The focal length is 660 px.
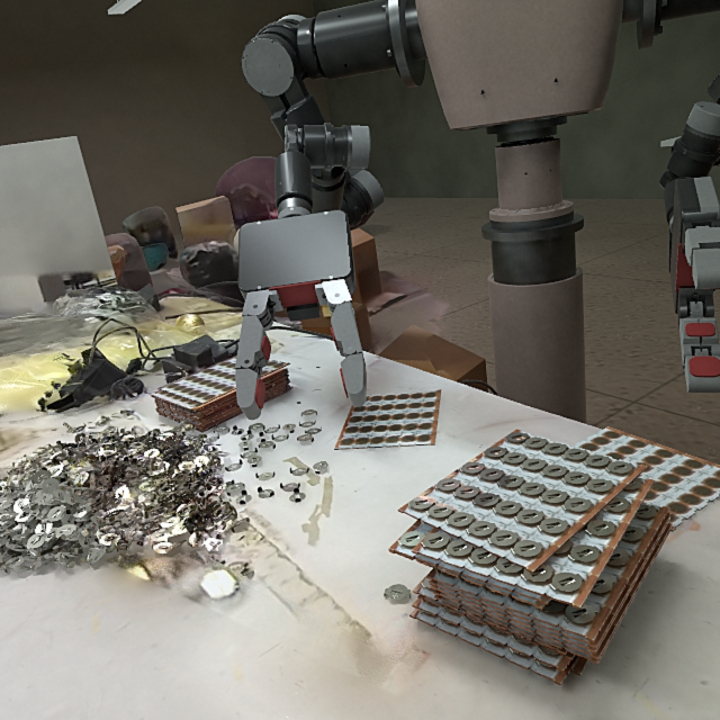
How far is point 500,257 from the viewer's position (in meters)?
1.081

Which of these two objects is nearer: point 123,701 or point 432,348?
point 123,701

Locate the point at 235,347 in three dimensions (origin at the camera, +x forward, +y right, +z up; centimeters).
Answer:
(110.2, -20.9, 2.2)

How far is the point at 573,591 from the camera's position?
0.395 meters

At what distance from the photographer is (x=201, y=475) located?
0.757m

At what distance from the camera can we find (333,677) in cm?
45.3

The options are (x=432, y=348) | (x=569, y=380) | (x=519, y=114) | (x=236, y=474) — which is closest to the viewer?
(x=236, y=474)

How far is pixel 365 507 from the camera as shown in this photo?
0.646m

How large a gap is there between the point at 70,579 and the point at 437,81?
832mm

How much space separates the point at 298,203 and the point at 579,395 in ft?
1.962

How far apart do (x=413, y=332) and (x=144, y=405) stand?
4.879 ft

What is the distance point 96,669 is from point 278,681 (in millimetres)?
146

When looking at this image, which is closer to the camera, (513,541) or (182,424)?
(513,541)

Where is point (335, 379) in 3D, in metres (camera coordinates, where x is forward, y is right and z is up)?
(0.980, -0.036, -0.029)

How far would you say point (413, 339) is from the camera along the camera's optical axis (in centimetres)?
230.6

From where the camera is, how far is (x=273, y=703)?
17.32 inches

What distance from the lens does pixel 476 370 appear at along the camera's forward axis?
6.538 ft
